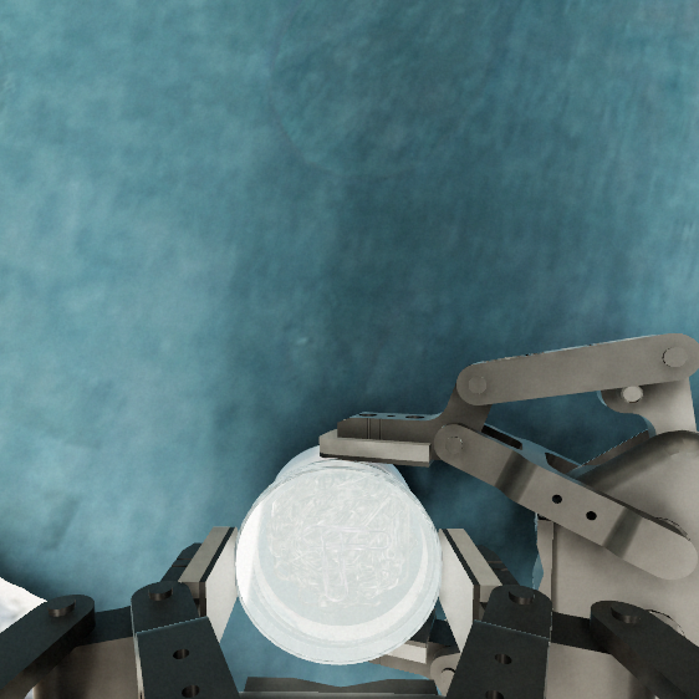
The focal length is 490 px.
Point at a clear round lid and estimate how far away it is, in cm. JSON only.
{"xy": [332, 545], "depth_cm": 14.3}
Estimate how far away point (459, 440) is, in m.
0.142
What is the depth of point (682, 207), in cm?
17.6
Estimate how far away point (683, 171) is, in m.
0.175
